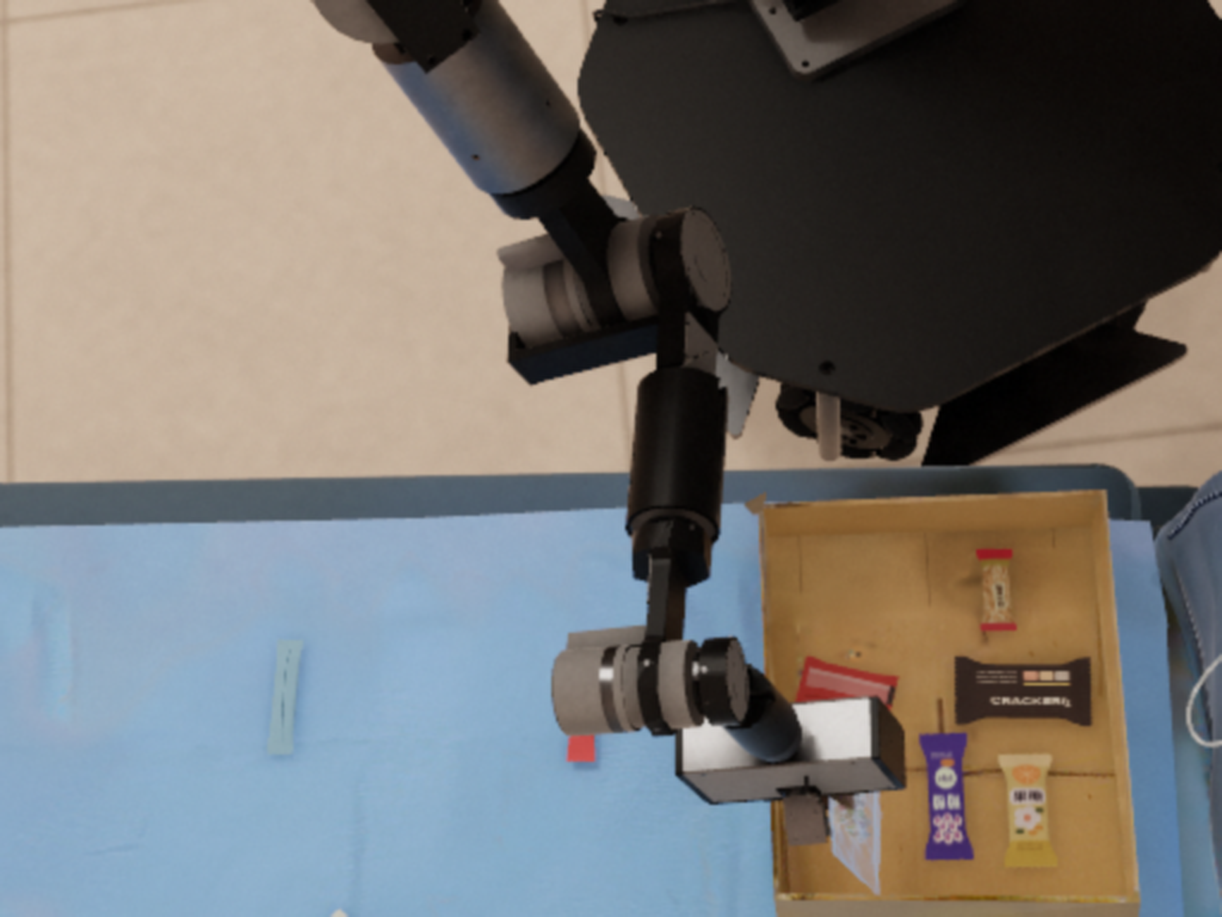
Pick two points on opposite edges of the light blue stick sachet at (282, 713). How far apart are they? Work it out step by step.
Real size ≈ 9.4 cm
Opposite edges: (279, 754), (290, 640)
Apparent size = √((290 − 279)² + (754 − 640)²) = 115 px
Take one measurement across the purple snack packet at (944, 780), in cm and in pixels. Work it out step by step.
Real size ≈ 9.8 cm
Opposite edges: (942, 733), (950, 859)
Apparent size = √((950 − 942)² + (859 − 733)²) = 126 px
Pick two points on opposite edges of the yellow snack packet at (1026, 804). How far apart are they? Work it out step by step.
Real size ≈ 8.6 cm
Opposite edges: (1024, 755), (1030, 866)
Apparent size = √((1030 − 1024)² + (866 − 755)²) = 111 px
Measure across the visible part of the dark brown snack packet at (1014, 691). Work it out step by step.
Real size ≈ 10.3 cm
Opposite edges: (954, 691), (1090, 691)
Apparent size = 1090 − 954 = 136 px
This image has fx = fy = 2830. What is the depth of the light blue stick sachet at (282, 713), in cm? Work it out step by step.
Depth = focal length × real size / apparent size = 2830 × 9.4 / 115 = 231.3 cm
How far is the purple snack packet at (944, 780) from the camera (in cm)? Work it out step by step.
Depth = focal length × real size / apparent size = 2830 × 9.8 / 126 = 220.1 cm
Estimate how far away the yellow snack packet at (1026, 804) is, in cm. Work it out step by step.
Depth = focal length × real size / apparent size = 2830 × 8.6 / 111 = 219.3 cm
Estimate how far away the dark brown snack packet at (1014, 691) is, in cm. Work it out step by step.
Depth = focal length × real size / apparent size = 2830 × 10.3 / 136 = 214.3 cm
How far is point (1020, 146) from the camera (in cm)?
241.5
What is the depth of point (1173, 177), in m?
2.392
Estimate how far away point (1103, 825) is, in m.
2.147
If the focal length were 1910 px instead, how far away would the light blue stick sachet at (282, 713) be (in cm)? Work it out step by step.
Depth = focal length × real size / apparent size = 1910 × 9.4 / 115 = 156.1 cm
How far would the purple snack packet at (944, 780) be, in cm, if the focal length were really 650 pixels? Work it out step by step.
Depth = focal length × real size / apparent size = 650 × 9.8 / 126 = 50.6 cm
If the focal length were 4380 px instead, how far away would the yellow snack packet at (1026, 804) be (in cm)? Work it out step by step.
Depth = focal length × real size / apparent size = 4380 × 8.6 / 111 = 339.4 cm
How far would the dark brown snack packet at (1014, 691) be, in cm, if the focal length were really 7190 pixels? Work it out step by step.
Depth = focal length × real size / apparent size = 7190 × 10.3 / 136 = 544.5 cm
